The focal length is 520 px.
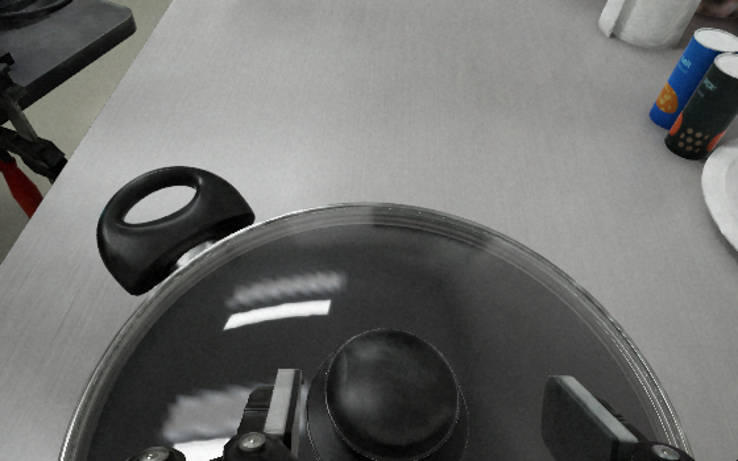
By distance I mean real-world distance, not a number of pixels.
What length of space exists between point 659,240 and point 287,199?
30.6 centimetres

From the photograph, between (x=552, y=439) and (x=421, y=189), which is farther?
(x=421, y=189)

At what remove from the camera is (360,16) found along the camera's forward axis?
2.103 ft

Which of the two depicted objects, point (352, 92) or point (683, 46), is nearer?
point (352, 92)

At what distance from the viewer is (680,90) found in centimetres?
49.9

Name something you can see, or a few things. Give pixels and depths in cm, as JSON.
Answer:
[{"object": "black shaker", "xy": [712, 115], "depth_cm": 46.3}, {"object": "black pot", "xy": [144, 256], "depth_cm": 26.2}]

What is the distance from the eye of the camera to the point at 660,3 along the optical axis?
590 millimetres

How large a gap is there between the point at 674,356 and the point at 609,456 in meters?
0.290

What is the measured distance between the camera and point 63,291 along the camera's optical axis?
366 millimetres

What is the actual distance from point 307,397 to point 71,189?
1.116ft

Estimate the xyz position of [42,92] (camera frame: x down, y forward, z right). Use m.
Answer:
(-0.132, 0.490, -0.312)

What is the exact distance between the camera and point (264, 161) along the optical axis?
1.525 feet

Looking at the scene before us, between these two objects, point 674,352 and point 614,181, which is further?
point 614,181

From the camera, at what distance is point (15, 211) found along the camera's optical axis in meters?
1.576

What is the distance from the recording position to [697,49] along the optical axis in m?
0.472

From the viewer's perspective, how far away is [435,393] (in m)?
0.173

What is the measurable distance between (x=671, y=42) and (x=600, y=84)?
0.136 meters

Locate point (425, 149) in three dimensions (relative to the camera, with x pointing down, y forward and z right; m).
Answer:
(-0.076, 0.488, 0.052)
